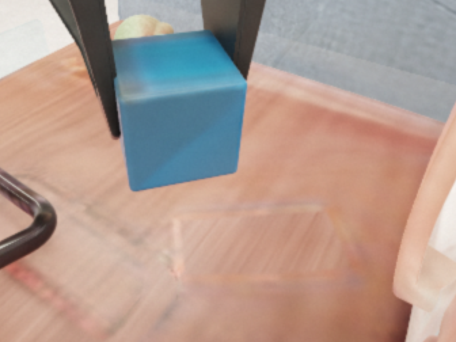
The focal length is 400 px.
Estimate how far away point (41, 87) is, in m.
0.27
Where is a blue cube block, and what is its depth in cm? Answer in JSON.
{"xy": [198, 95], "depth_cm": 9.3}
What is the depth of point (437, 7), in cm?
29.0
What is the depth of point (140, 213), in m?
0.18
